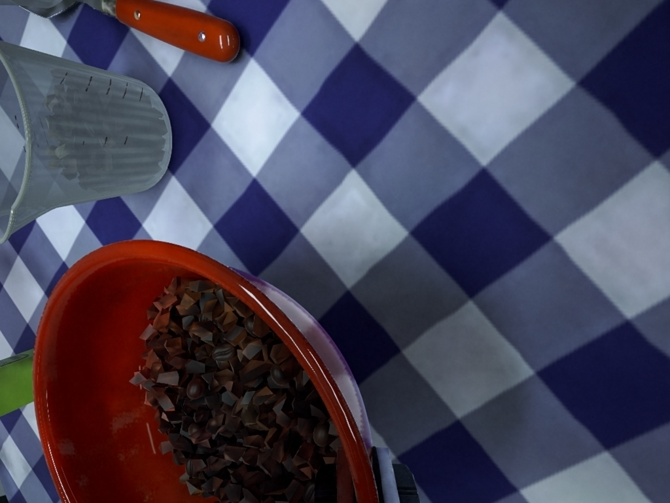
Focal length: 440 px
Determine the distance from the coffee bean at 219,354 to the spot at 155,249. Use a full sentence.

A string stretched from the coffee bean at 219,354 to the spot at 155,249 would measure 58 millimetres.

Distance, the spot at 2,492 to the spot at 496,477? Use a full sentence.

As the crow flies, the spot at 2,492 to the spot at 496,477 is 1464 millimetres.

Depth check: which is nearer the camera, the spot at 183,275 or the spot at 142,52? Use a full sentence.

Of the spot at 142,52 and the spot at 183,275, the one nearer the lens is the spot at 183,275.

